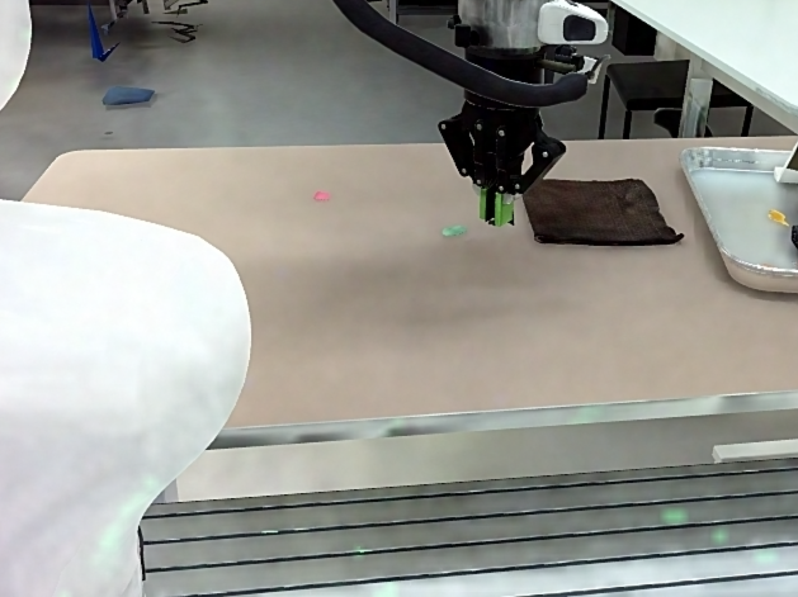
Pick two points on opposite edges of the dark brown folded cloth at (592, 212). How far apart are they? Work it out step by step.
Physical size ~ 15.5 cm
Opposite edges: (526, 212), (659, 212)
Size in the image = 659 - 526 = 133 px
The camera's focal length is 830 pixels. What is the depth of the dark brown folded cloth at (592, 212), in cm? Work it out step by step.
Distance = focal length * physical size / size in the image = 830 * 15.5 / 133 = 96.7 cm
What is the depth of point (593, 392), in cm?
66.0
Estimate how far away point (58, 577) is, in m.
0.353
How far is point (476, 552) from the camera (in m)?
0.697
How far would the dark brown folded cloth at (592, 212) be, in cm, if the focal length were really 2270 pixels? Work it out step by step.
Distance = focal length * physical size / size in the image = 2270 * 15.5 / 133 = 264.5 cm
